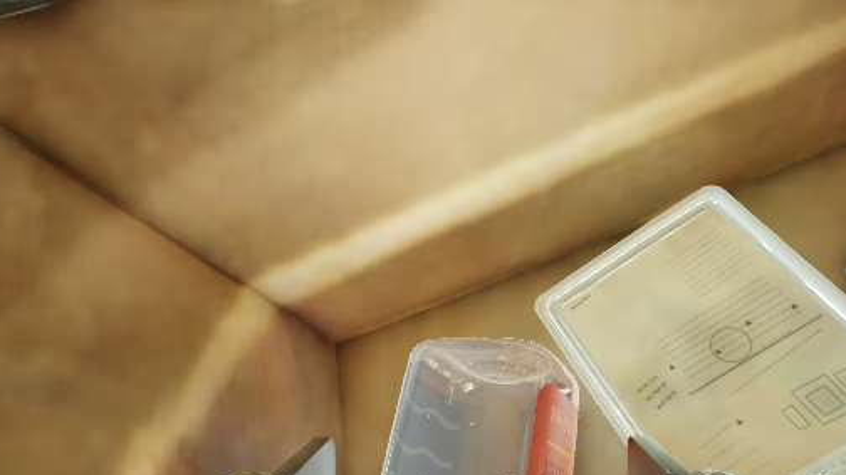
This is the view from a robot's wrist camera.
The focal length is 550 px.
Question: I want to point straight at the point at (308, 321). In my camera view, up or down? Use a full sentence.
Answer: In the camera picture, the jaws need to travel toward the point at (308, 321) by going up.

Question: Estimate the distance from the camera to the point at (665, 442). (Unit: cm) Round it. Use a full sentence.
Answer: The distance between the lens and the point at (665, 442) is 20 cm.

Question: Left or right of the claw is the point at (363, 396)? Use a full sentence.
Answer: To bring the tool in line with the point at (363, 396), nudge it left.

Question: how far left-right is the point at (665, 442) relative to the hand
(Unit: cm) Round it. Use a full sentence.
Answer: The lateral shift required before the jaws line up with the point at (665, 442) is 7 cm right.

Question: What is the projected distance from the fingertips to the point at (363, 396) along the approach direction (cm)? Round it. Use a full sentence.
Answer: The point at (363, 396) lies ahead of the gripper tips, along the gripper axis, by 11 cm.

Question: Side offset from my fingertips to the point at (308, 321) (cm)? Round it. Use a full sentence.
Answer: To be in line with the point at (308, 321), the fingertips should slide 9 cm left.

